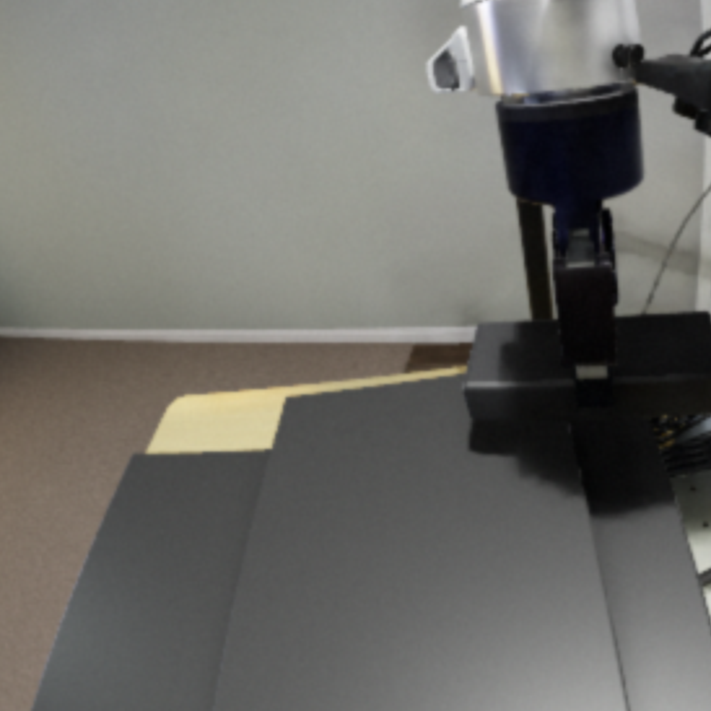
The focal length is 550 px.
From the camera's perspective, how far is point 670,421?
18.26 inches

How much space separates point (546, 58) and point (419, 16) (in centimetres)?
158.8

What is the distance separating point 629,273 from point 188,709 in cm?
198.9

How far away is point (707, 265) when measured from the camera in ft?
5.55

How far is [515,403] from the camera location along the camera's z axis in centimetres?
31.7

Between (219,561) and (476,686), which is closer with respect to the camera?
(476,686)

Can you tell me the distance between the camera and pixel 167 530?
1.439 feet

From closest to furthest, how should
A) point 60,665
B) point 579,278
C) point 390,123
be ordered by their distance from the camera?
point 579,278 → point 60,665 → point 390,123

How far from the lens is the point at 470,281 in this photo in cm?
211.9

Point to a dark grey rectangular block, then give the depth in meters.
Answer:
(512, 356), 0.327 meters

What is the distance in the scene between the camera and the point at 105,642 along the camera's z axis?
1.195ft

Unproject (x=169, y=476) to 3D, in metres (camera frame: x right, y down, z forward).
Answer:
(-0.176, 0.114, 0.489)

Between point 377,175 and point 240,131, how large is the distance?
0.59 metres

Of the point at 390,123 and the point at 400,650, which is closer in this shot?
the point at 400,650

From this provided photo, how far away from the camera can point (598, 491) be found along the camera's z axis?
0.35m

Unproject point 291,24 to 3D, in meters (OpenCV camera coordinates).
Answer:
(-0.264, -1.113, 1.631)

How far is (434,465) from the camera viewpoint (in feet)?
1.25

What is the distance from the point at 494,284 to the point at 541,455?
5.961ft
